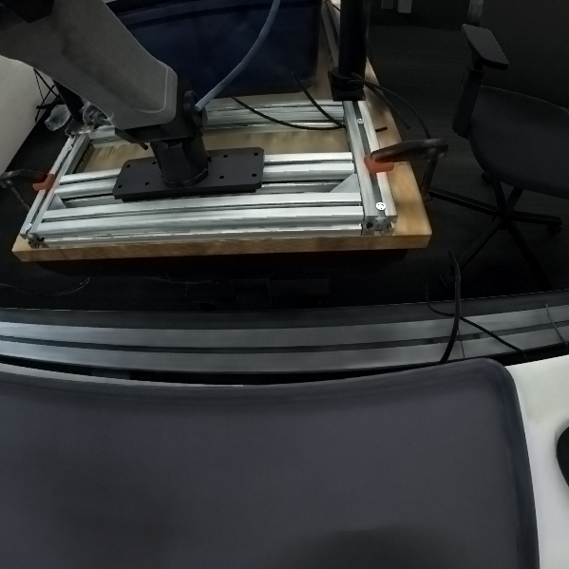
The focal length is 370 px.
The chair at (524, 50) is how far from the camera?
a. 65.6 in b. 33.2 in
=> b. 33.2 in
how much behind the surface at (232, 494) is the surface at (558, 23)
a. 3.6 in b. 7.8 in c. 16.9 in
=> c. 16.9 in
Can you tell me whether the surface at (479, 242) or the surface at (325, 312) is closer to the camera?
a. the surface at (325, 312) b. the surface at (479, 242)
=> a. the surface at (325, 312)
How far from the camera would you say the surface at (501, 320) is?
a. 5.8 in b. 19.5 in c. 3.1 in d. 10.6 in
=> b. 19.5 in
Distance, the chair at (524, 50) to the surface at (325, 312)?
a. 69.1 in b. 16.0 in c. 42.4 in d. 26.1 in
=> c. 42.4 in
